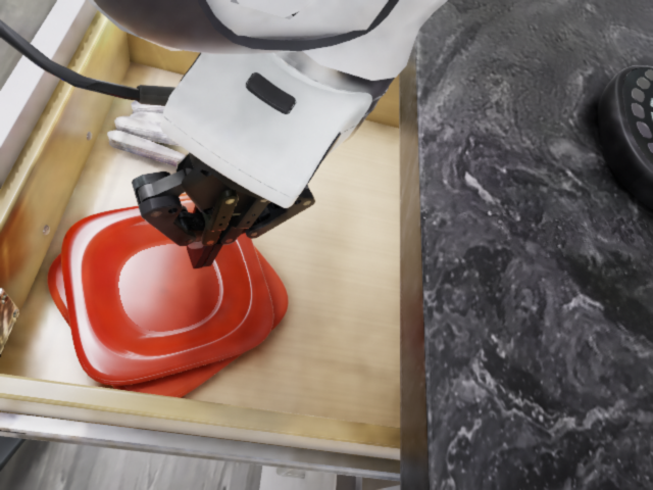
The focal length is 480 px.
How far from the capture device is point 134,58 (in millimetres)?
513

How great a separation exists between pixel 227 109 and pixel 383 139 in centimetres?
38.6

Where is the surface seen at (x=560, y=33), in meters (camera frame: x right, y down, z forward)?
(0.228, -0.206, 0.468)

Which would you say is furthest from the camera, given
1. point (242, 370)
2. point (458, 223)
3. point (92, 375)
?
point (242, 370)

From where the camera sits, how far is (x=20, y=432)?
0.977 feet

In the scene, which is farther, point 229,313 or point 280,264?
point 280,264

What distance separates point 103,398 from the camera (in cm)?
27.7

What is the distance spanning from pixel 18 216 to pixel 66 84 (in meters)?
0.119

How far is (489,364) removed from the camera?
0.267 meters

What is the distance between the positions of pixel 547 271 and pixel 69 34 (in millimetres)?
403

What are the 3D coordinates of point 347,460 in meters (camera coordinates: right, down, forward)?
(0.014, 0.149, 0.332)

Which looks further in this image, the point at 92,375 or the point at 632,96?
the point at 632,96

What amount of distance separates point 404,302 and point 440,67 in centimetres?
20.5

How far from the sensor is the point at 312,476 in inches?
19.87

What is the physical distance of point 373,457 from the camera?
1.108 feet

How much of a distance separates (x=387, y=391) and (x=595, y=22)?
16.86 inches

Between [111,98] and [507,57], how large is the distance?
1.241 feet

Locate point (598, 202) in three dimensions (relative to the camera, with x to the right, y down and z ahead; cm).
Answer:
(20.3, -3.2, 35.8)

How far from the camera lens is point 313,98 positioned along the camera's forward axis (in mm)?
205

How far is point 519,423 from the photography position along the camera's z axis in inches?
10.03

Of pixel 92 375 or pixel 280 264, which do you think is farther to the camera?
pixel 280 264

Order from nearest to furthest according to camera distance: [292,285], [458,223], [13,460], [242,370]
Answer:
[458,223]
[242,370]
[292,285]
[13,460]

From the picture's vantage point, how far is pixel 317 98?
205 millimetres
